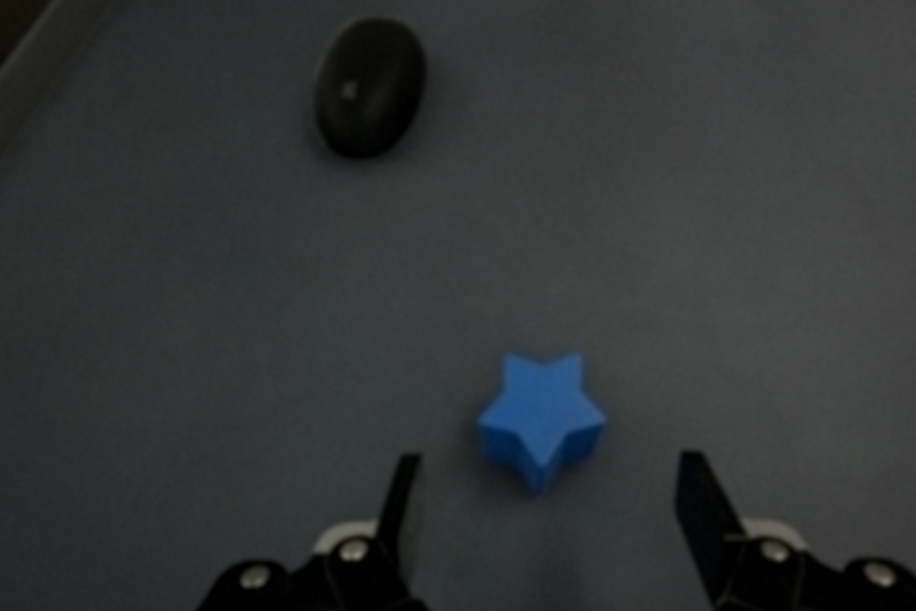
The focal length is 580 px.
- Exercise: find the lateral displacement from the fingertips to the blue block at pixel (530, 439). (in m) Return JSON. Positive means right.
- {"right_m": -0.005}
- How big a vertical shift, in the gripper frame, aims the gripper at the black computer mouse at pixel (370, 102), in m? Return JSON. Count up as positive.
- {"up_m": 0.100}
- Where does point (663, 553) lie vertically with respect to the gripper's line of approach, according to the wrist camera, in m? Return JSON. Positive means up.
- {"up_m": -0.055}
- Using the camera on the wrist, should the hand be nudged up or down to point right at point (620, 553)? Return JSON.
- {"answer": "down"}
- Robot, how far forward along the tool axis is the black computer mouse at pixel (370, 102) from your fingertips, in m? Return JSON.
- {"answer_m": 0.170}
- Do we move right or left to line up with point (620, 553)? Return JSON.
- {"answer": "right"}
